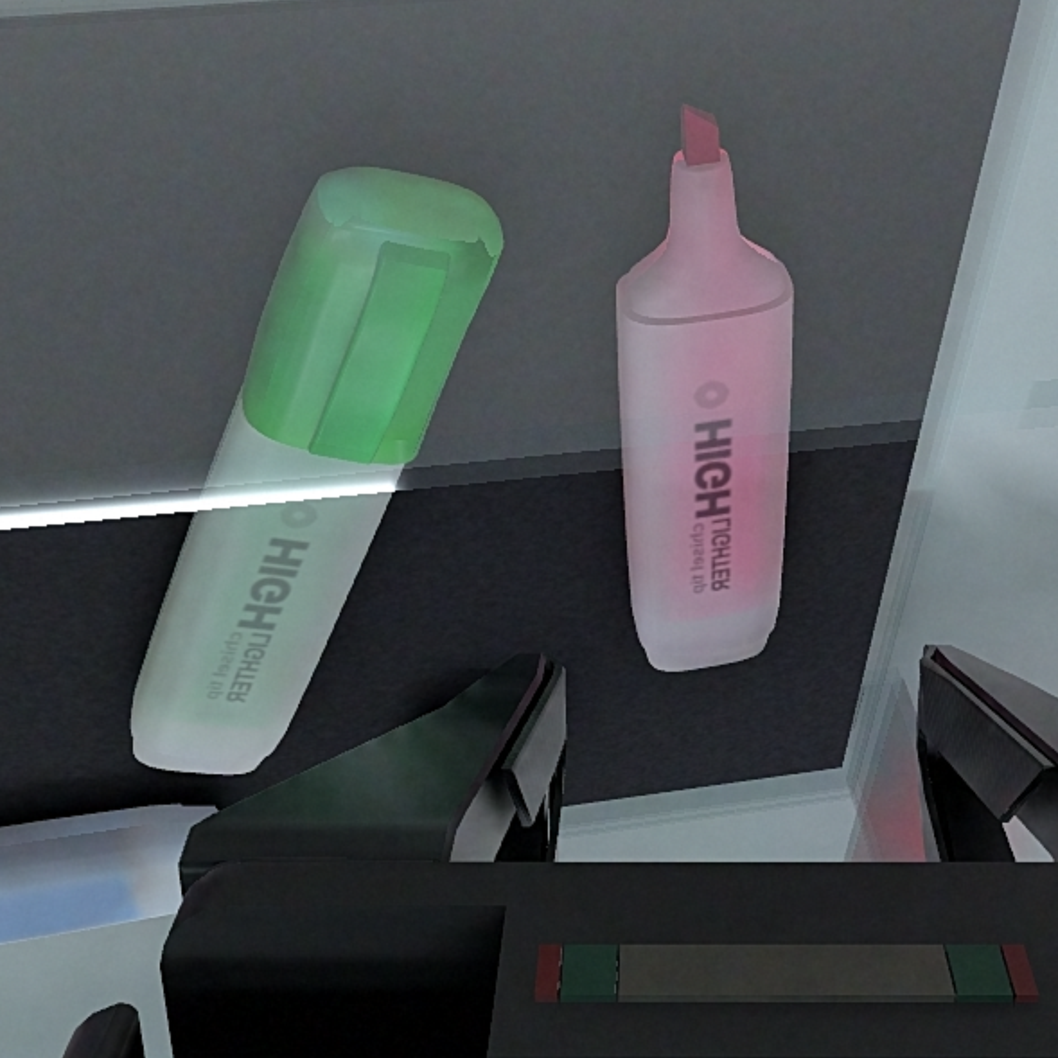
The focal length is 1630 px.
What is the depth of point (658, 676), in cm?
29.2
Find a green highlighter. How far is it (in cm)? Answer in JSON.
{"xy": [229, 703], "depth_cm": 25.2}
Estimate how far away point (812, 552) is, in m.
0.28
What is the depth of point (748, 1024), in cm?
10.5
